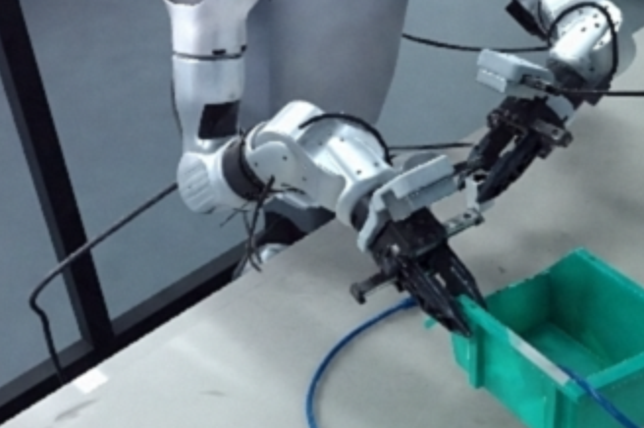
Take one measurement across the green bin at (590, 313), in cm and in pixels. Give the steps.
Physical size ≈ 13.5 cm
Edges: (521, 419), (617, 271)
Apparent size = √((617 − 521)² + (419 − 271)²) = 176 px
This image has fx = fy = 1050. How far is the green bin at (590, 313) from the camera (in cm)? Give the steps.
Depth = focal length × physical size ÷ apparent size = 1050 × 13.5 ÷ 176 = 80.5 cm
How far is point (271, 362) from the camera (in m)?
0.938
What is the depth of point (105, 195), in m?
2.695
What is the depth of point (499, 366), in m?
0.783
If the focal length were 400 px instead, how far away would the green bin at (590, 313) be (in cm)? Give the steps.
Depth = focal length × physical size ÷ apparent size = 400 × 13.5 ÷ 176 = 30.7 cm
